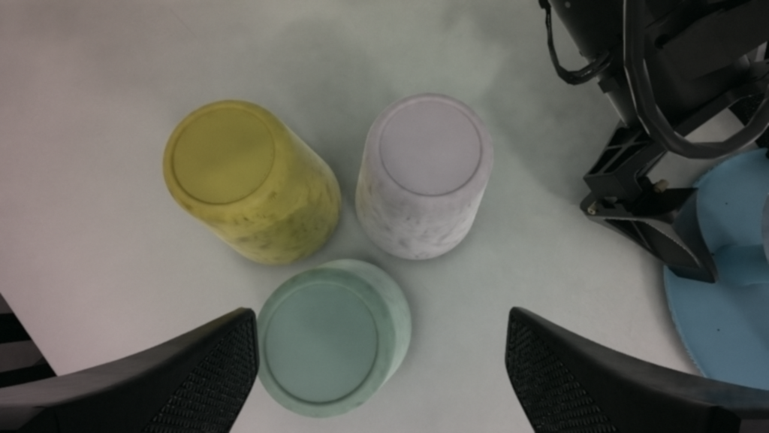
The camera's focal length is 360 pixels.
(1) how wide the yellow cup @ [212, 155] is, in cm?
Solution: About 6.0 centimeters.
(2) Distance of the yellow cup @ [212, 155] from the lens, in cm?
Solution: About 15.5 centimeters.
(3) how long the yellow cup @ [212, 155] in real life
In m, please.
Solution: About 0.100 meters.
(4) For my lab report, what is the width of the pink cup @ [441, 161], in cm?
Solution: About 5.6 centimeters.
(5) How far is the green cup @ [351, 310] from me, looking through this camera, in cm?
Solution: About 14.1 centimeters.
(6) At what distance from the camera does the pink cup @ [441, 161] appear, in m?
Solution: About 0.152 meters.
